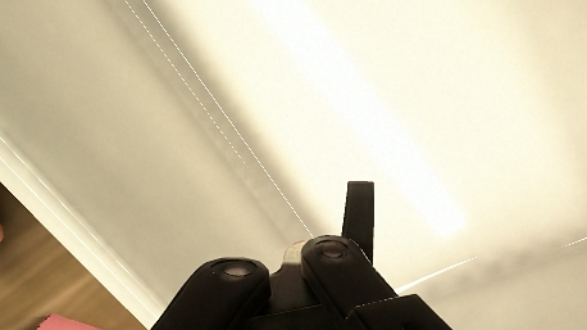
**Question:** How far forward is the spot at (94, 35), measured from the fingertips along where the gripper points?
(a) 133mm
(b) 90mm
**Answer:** b

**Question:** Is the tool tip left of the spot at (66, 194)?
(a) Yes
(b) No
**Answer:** b

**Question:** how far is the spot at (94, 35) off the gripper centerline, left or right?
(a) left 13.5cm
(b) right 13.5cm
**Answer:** a

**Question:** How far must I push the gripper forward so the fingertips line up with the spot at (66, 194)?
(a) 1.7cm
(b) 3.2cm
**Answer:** b

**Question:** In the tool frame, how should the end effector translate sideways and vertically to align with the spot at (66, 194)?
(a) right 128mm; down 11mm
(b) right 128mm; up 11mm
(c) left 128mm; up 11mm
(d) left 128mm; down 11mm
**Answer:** d

